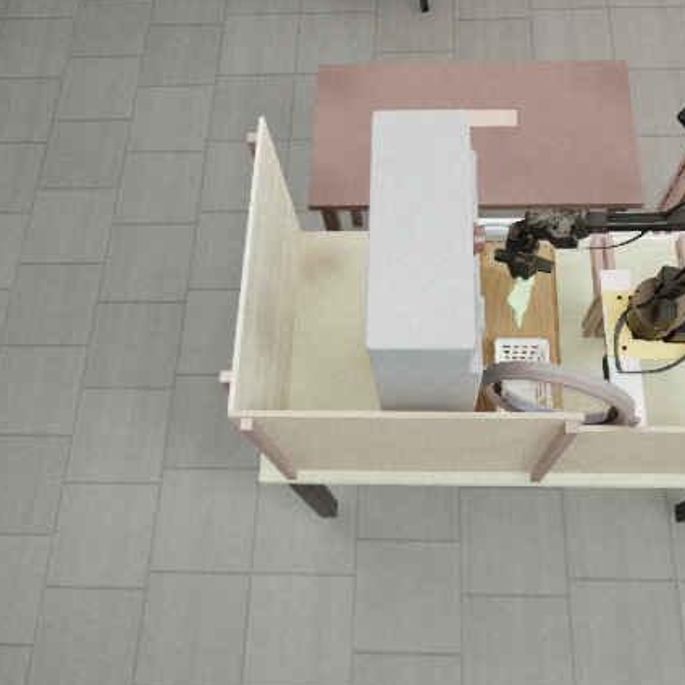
In this picture, how far from the camera is the spot at pixel <500, 100>? Roughly is fine. Answer: about 1.8 m
Please verify whether the lens is less than 2 m from the washing machine at <435, 285>. Reply YES or NO. Answer: YES
Depth to the spot at pixel <58, 218>, please. Roughly is fine. Answer: about 2.7 m
What's the distance to the spot at pixel <283, 383> from the camera position? Roughly is fine. Answer: about 1.5 m
